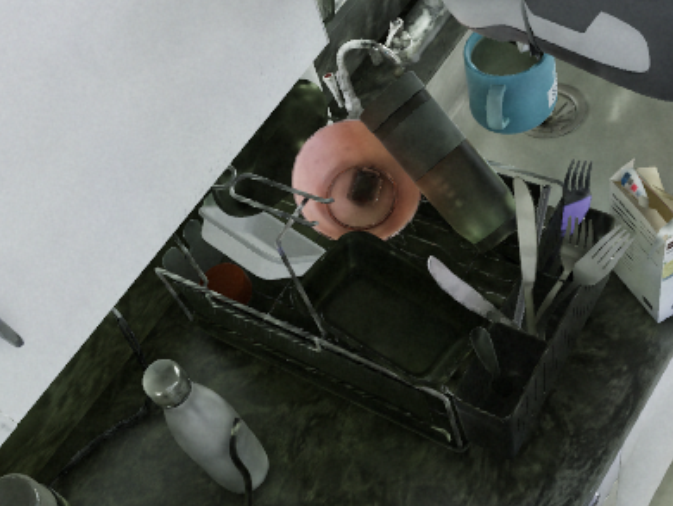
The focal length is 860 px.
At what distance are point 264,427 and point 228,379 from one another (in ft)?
0.293

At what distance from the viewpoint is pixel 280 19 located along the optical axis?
2.193 feet

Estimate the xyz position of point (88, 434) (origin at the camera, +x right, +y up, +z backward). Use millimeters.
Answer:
(-329, -241, -1107)

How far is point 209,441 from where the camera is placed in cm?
88.3

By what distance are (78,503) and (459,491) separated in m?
0.476

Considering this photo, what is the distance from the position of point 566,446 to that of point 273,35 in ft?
1.861

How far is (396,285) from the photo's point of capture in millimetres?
967

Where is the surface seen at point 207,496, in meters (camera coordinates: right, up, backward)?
(-0.156, -0.295, -1.021)

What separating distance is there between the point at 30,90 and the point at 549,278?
0.584 meters

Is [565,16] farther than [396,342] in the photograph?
No

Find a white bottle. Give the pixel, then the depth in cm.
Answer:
[213, 432], 88.0 cm

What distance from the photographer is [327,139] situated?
40.38 inches

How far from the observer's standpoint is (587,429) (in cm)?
96.6

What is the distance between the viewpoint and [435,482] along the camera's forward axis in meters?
0.969

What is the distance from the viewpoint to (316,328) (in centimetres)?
110.3

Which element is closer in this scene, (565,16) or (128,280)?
(565,16)

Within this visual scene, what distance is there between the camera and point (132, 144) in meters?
0.585

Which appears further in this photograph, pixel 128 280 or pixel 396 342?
pixel 396 342
